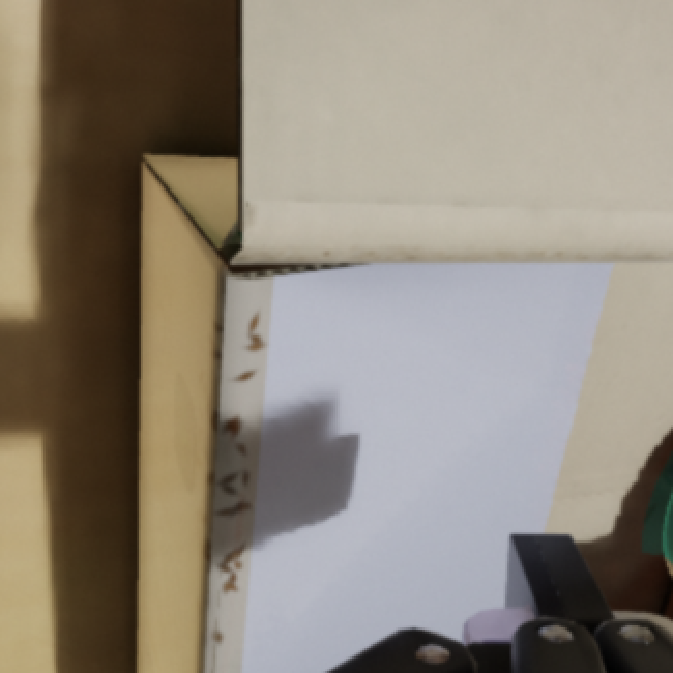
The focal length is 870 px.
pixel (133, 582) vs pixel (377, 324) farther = pixel (133, 582)
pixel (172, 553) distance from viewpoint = 23.4 cm
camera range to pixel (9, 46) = 22.5 cm
